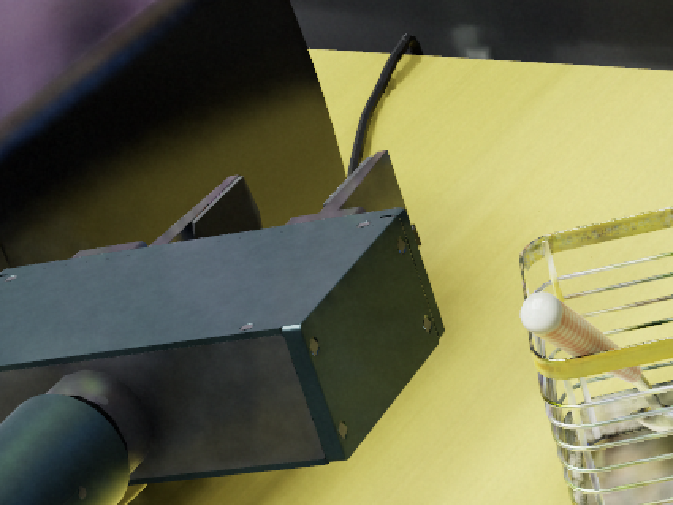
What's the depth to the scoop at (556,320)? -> Roughly 98.5 cm from the viewpoint.
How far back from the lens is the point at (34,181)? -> About 107.7 cm.
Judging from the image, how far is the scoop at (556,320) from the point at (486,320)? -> 27.4 cm or so.
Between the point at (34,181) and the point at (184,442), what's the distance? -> ~29.7 cm
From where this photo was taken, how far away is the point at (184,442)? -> It's 80.2 cm away.
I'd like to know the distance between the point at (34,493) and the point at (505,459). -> Close to 43.8 cm.
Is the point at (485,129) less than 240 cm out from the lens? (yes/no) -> yes
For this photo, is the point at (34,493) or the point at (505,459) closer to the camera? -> The point at (34,493) is nearer.
